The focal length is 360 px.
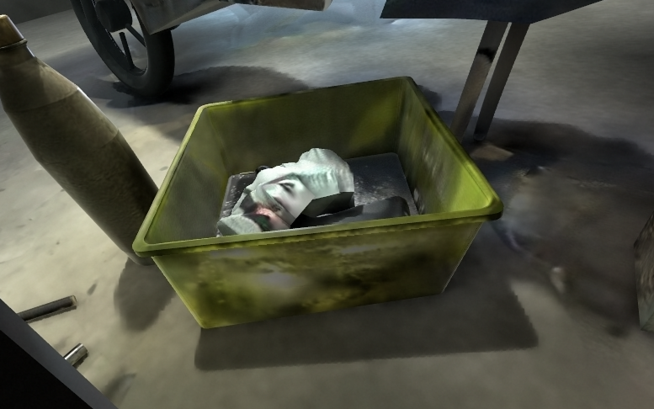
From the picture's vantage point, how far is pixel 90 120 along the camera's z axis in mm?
400

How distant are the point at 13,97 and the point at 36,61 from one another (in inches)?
1.79

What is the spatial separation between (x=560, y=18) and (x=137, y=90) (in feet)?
4.536

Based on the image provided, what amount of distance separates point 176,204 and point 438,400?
370mm

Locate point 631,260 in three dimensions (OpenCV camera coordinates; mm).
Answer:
(371, 70, 487)

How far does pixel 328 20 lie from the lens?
1655mm

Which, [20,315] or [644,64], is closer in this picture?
[20,315]

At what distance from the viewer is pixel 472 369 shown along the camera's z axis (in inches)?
15.44

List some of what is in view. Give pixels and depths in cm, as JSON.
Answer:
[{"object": "bottle", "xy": [63, 139], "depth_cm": 37.9}, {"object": "yellow-green container", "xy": [336, 273], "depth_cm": 41.0}]

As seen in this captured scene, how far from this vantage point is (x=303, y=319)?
0.452 metres

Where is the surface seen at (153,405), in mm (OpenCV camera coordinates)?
(-193, 222, 378)

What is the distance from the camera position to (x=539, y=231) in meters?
0.538

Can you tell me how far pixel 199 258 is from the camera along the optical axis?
0.371 meters

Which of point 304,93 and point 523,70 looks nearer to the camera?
point 304,93

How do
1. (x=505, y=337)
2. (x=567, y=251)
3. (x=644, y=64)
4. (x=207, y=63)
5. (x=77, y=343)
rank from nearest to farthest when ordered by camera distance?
1. (x=505, y=337)
2. (x=77, y=343)
3. (x=567, y=251)
4. (x=644, y=64)
5. (x=207, y=63)

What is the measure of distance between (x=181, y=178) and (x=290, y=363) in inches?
10.92

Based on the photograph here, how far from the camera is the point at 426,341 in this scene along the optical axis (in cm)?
41.9

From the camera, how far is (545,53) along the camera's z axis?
104.2cm
